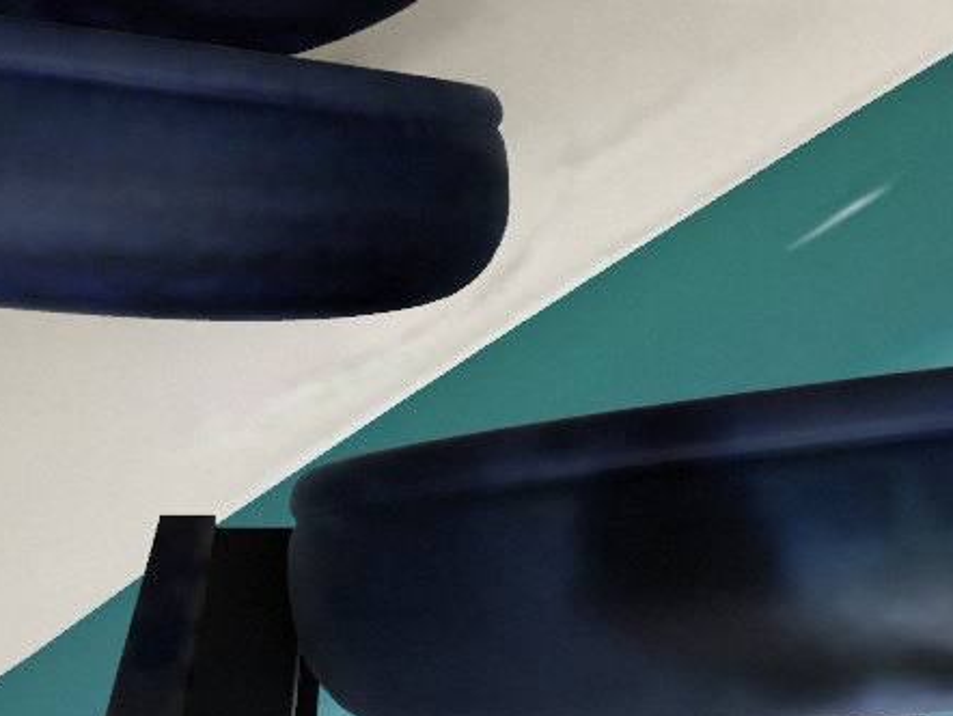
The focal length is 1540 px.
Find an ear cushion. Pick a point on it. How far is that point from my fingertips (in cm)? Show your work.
Where the fingertips would meet: at (419, 623), depth ≈ 13.0 cm
Ear cushion: at (266, 223), depth ≈ 12.3 cm
Forward = object depth − fingertip depth = 12.3 − 13.0 = -0.7 cm
Right of the fingertips ≈ -1.2 cm
Down from the fingertips ≈ -3.3 cm
Total distance = √(forward² + right² + down²) = √((-0.7)² + (-1.2)² + (-3.3)²) = 3.6 cm
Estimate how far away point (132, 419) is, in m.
0.239
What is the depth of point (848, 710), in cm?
8.9
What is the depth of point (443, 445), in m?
0.097
